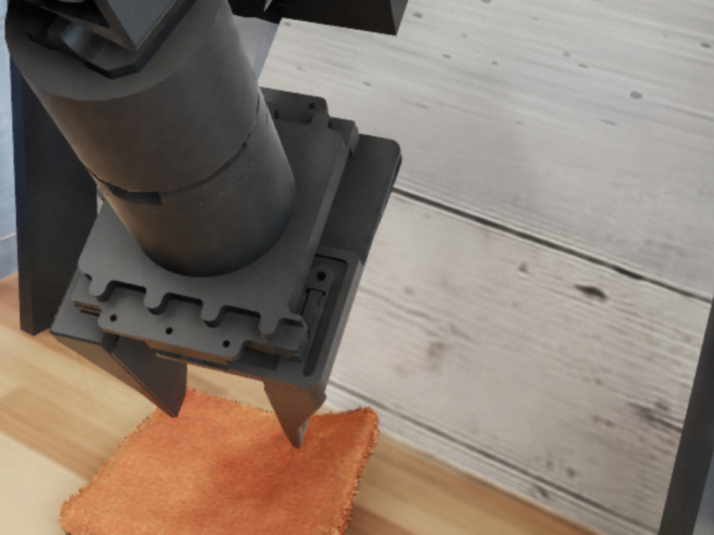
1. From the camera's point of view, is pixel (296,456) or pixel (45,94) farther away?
pixel (296,456)
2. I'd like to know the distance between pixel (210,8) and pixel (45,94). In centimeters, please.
4.7
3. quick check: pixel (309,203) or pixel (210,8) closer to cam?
pixel (210,8)
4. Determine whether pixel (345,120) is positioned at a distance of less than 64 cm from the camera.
Yes.
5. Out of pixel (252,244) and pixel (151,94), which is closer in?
pixel (151,94)
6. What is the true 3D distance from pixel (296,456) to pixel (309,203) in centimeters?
14.1
